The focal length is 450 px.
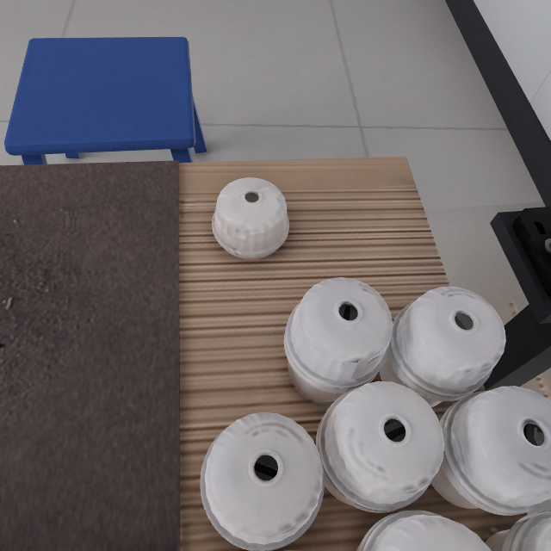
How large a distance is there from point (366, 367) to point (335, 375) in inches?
0.56

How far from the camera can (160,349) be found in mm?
247

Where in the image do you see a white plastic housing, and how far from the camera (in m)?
(341, 495), 0.183 m

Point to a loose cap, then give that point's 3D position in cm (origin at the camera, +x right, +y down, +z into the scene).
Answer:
(263, 210), at (-0.7, -3.8, 26.6)

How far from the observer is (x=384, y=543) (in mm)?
161

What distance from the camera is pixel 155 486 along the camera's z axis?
0.211 metres

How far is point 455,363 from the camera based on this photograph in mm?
190

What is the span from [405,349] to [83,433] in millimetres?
159

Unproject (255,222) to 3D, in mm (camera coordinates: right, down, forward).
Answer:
(-12, -31, 263)

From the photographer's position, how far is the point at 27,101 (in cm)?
71.3

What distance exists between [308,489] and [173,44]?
848 mm

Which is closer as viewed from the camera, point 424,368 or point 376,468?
point 376,468

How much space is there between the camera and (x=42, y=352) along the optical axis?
9.50 inches

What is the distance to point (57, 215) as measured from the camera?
0.289 meters

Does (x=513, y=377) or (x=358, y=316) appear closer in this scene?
(x=358, y=316)

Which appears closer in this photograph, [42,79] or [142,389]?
[142,389]

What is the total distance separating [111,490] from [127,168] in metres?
0.205

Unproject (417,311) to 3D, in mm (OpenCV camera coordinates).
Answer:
(63, 16, 202)

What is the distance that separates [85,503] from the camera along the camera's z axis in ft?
0.675

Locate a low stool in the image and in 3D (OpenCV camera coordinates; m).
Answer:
(116, 105), at (-0.253, -0.270, 0.723)
